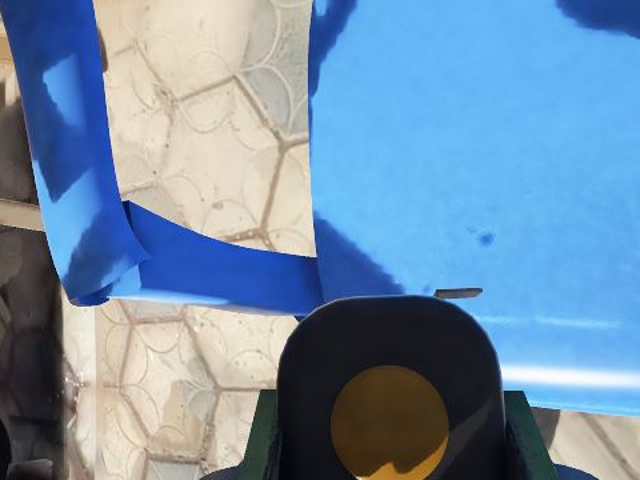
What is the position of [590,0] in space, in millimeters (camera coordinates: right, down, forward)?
(159, -141, 323)

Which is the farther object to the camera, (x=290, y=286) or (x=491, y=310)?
(x=290, y=286)

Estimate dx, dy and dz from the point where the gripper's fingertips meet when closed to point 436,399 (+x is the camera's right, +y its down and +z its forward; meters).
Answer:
(0.009, -0.011, -0.026)

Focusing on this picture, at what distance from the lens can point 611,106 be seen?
0.318 meters

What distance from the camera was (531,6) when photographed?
0.340 metres

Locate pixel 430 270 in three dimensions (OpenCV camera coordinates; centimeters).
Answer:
(7.5, 2.0, 37.8)

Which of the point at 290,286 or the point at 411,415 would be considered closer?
the point at 411,415

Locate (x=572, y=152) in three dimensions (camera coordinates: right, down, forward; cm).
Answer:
(15.2, -5.2, 32.9)

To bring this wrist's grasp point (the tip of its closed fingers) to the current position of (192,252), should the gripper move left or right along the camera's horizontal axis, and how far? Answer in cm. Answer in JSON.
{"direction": "left", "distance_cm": 9.7}

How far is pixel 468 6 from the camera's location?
359mm

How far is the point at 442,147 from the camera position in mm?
371

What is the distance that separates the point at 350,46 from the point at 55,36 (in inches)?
7.35

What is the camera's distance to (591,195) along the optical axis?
324mm

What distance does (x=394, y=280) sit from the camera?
0.392m

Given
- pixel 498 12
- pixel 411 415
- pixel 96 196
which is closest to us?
pixel 411 415

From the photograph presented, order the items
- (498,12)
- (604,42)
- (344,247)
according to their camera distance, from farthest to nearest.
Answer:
(344,247) > (498,12) > (604,42)

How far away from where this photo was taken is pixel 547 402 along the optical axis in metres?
0.349

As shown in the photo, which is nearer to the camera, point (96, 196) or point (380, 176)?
point (96, 196)

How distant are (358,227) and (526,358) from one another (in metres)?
0.142

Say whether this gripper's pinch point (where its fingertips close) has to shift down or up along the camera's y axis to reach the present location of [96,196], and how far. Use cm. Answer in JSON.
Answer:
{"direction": "up", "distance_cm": 7.3}

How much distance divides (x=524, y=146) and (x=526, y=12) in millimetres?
82

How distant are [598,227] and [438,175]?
10.5 centimetres

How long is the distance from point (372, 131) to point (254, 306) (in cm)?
14.5

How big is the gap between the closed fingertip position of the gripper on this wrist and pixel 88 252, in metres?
0.197

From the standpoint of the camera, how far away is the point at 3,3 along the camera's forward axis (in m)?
0.298

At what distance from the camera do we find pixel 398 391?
141mm

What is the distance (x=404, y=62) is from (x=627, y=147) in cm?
15.2
